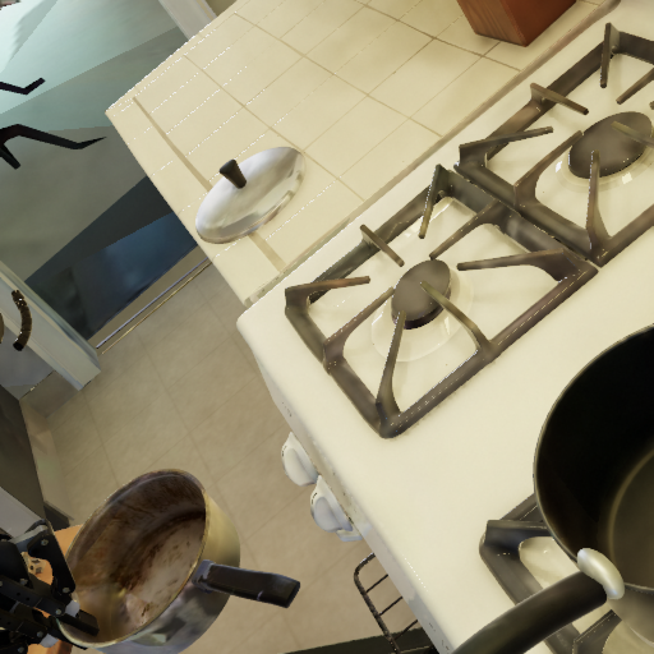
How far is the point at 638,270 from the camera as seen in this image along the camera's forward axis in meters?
0.824

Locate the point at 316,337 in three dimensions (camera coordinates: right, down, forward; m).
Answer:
(-0.010, 0.010, 0.986)

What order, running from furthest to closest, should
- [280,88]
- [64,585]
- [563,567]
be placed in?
[280,88] → [64,585] → [563,567]

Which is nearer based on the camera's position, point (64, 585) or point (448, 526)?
point (448, 526)

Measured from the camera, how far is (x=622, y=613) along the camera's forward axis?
1.829 ft

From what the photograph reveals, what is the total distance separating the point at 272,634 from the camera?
2014mm

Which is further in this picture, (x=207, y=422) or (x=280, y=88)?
(x=207, y=422)

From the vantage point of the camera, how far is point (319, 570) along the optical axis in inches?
80.95

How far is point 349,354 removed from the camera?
0.962 metres

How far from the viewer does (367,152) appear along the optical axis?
1.163 metres

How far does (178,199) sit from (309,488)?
3.403 ft

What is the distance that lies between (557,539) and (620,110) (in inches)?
22.95

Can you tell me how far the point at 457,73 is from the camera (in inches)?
45.99

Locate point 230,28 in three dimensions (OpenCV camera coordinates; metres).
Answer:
(-0.157, -0.487, 1.664)

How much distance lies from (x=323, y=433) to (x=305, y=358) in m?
0.114

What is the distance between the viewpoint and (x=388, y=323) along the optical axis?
965mm

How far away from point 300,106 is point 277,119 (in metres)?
0.036

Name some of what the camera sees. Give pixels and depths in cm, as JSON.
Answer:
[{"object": "silver lid", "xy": [235, 215], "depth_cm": 120.4}, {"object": "stove grate", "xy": [524, 192], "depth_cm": 94.4}, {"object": "oven rack", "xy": [374, 615], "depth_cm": 113.8}, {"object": "stove knob", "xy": [298, 456], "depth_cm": 97.3}, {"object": "silver pan", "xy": [173, 543], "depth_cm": 89.8}, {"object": "burner grate", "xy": [383, 415], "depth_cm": 84.4}]
